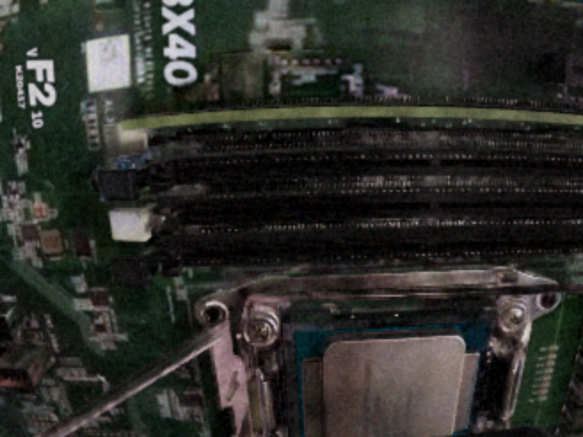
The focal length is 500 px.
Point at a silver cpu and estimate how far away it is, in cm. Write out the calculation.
Pixel: (359, 402)
Edge pixels: (298, 397), (475, 388)
Apparent size = √((475 - 298)² + (397 - 388)²) = 177 px
Real size ≈ 5.1 cm
Depth = focal length · real size / apparent size = 500 · 5.1 / 177 = 14.4 cm
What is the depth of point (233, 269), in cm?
12.6
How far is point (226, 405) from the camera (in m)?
0.126
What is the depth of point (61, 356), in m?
0.135
